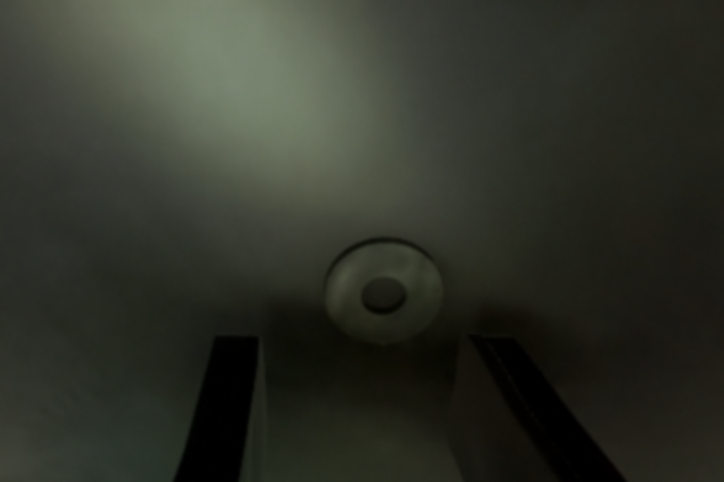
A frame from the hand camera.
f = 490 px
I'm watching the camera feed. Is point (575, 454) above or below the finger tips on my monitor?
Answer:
Point (575, 454) appears below the finger tips in the picture.
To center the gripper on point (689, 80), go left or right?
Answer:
Right, as far as I can tell.
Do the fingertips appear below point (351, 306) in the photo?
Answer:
Yes.
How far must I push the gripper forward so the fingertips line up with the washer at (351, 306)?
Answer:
0.008 m in the pointing direction.
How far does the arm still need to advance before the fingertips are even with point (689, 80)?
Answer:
0.006 m in the pointing direction.
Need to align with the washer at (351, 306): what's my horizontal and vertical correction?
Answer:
Shift it 0.001 m left and 0.010 m up.
